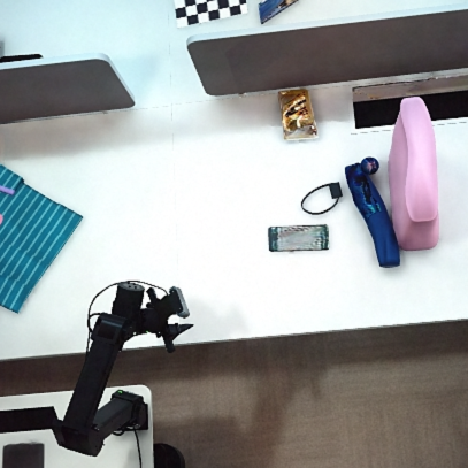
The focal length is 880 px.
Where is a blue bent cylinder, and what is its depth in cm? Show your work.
Position in the image: (380, 227)
Opposite edges: (360, 163), (385, 267)
Apparent span = sqrt((385 - 360)^2 + (267 - 163)^2) = 107 px
Physical span ≈ 28.9 cm
Depth = focal length * physical span / apparent span = 880 * 28.9 / 107 = 237.7 cm
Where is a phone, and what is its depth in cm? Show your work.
Position in the image: (321, 236)
Opposite edges: (268, 239), (328, 237)
Apparent span = sqrt((328 - 268)^2 + (239 - 237)^2) = 60 px
Physical span ≈ 16.5 cm
Depth = focal length * physical span / apparent span = 880 * 16.5 / 60 = 242.0 cm
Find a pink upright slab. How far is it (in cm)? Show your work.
Position in the image: (412, 133)
Opposite edges: (408, 97), (416, 250)
Apparent span = sqrt((416 - 408)^2 + (250 - 97)^2) = 153 px
Physical span ≈ 39.6 cm
Depth = focal length * physical span / apparent span = 880 * 39.6 / 153 = 227.8 cm
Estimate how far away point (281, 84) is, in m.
2.456
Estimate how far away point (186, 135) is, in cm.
249.6
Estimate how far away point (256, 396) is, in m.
3.032
